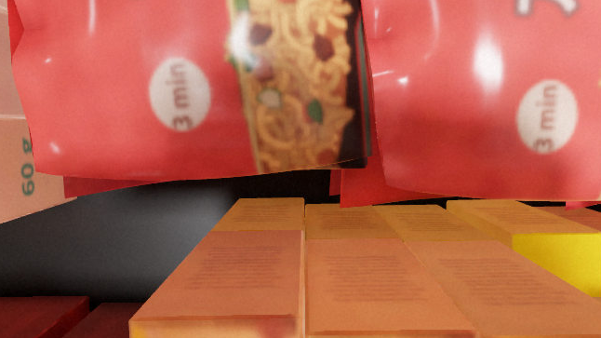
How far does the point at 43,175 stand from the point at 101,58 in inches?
5.44

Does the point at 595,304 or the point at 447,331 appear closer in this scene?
the point at 447,331

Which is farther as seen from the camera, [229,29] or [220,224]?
[220,224]

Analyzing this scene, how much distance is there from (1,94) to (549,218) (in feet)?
0.927

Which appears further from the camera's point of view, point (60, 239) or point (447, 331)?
point (60, 239)

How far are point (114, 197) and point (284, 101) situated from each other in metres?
0.193

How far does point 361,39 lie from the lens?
0.699ft

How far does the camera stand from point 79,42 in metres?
0.194

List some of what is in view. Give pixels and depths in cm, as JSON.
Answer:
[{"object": "carton", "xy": [426, 228], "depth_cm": 26.5}]

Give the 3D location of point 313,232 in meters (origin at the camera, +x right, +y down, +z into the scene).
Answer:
(0.006, 0.030, 0.253)

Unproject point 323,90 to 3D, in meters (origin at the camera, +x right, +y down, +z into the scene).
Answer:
(0.009, -0.030, 0.201)

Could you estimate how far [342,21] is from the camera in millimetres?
205

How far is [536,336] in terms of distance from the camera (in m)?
0.131

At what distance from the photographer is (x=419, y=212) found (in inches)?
12.32

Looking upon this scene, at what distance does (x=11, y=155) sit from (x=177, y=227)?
0.368 feet

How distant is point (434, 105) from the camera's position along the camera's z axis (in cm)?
19.9

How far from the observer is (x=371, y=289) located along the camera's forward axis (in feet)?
0.538

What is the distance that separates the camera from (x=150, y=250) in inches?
13.71
